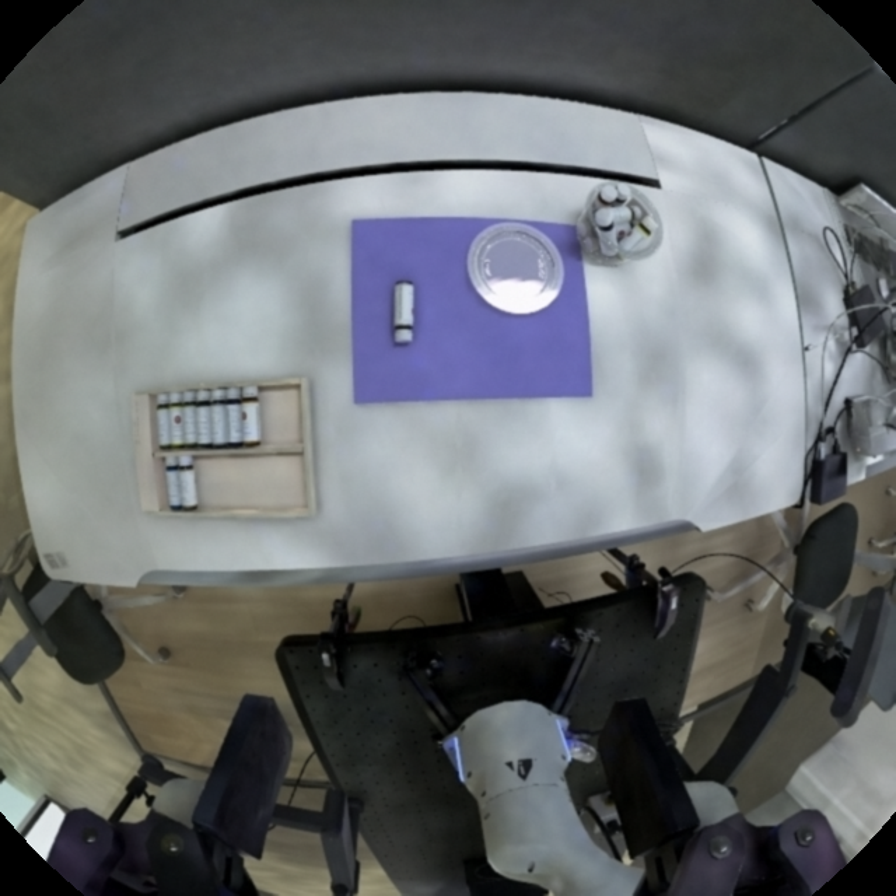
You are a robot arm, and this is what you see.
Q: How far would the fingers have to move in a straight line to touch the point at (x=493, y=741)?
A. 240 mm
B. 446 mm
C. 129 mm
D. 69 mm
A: B. 446 mm
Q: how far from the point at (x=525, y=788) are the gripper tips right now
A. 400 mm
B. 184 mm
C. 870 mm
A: A. 400 mm
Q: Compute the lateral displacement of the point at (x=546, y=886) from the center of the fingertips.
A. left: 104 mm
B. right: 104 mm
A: B. right: 104 mm
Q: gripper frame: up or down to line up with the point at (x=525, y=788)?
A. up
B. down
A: B. down
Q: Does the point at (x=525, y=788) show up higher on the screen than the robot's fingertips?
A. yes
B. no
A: B. no
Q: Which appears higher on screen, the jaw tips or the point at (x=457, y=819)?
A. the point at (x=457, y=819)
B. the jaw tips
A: B. the jaw tips
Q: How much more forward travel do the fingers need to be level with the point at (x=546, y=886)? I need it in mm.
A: 8 mm
